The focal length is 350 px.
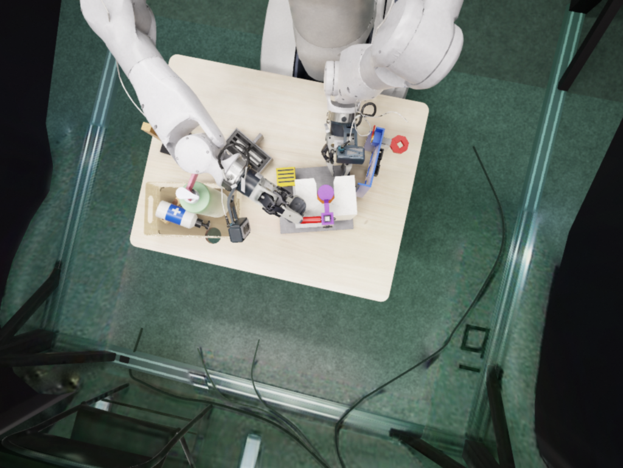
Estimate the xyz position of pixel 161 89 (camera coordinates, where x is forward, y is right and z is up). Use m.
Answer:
(0.686, -0.292, 0.281)

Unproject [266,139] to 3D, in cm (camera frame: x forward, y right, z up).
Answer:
(105.7, -13.6, 28.3)

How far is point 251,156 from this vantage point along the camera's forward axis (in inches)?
40.66

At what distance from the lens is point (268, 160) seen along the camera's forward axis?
1032mm

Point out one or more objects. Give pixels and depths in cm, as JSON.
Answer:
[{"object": "red octagonal knob", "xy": [396, 139], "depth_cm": 85.2}, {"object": "dark grey slotted tray", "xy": [261, 167], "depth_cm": 103.1}, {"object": "small bottle", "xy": [174, 211], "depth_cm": 100.0}]

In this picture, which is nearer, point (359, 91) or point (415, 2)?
point (415, 2)

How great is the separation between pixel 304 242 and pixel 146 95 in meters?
0.55

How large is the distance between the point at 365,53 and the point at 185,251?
2.438 ft

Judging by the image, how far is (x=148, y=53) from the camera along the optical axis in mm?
693

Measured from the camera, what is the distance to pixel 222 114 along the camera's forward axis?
1.06 meters

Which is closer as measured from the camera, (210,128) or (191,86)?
(210,128)

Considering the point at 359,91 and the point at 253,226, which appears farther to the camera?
the point at 253,226

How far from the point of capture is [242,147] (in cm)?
70.5

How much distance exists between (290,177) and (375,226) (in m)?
0.29

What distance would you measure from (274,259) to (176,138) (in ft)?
1.48

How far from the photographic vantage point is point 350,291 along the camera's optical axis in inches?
40.86

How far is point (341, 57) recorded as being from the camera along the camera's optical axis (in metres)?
0.76

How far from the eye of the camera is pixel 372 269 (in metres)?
1.04
